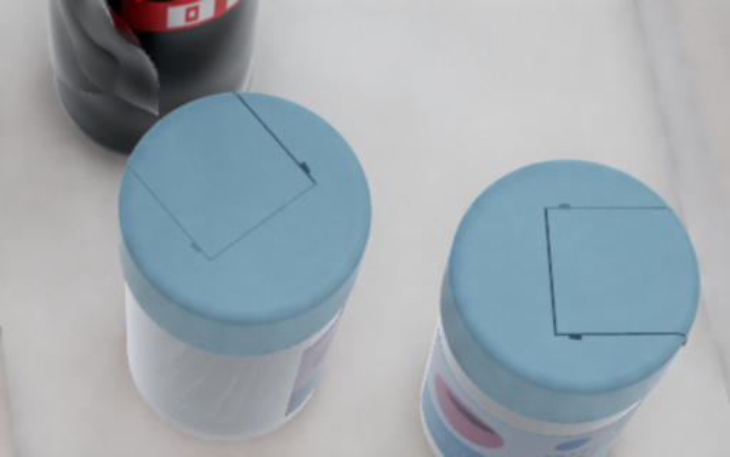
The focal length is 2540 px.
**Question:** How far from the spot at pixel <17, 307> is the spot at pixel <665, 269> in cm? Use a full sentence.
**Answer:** The spot at pixel <665, 269> and the spot at pixel <17, 307> sit about 15.3 centimetres from each other.

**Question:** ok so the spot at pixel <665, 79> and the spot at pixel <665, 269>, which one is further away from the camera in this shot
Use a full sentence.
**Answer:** Of the two, the spot at pixel <665, 79> and the spot at pixel <665, 269>, the farther is the spot at pixel <665, 79>.

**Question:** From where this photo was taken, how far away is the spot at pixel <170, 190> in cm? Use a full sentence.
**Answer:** Looking through the camera, the spot at pixel <170, 190> is about 49.1 centimetres away.

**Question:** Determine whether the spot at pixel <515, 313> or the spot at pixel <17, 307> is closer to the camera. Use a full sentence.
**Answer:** Looking at the spot at pixel <515, 313> and the spot at pixel <17, 307>, what sits nearer the lens is the spot at pixel <515, 313>.

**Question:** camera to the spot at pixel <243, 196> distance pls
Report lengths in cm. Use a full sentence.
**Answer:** The spot at pixel <243, 196> sits 49.2 centimetres from the camera.

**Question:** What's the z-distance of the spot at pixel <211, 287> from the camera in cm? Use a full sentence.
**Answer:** From where the picture was taken, the spot at pixel <211, 287> is about 48.4 centimetres away.

